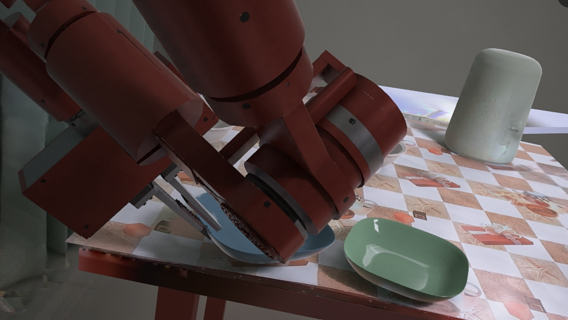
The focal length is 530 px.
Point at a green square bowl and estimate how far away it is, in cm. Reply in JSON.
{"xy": [426, 259], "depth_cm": 67.3}
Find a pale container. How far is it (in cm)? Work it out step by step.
Pixel: (478, 118)
Endpoints: (475, 159), (511, 51)
Size in the image = sqrt((511 - 475)**2 + (159 - 51)**2) = 114 px
Real size ~ 22.3 cm
Distance from the camera = focal length * real size / size in the image = 530 * 22.3 / 114 = 103.7 cm
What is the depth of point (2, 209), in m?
1.192
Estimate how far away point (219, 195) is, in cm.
32.7
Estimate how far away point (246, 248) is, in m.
0.579
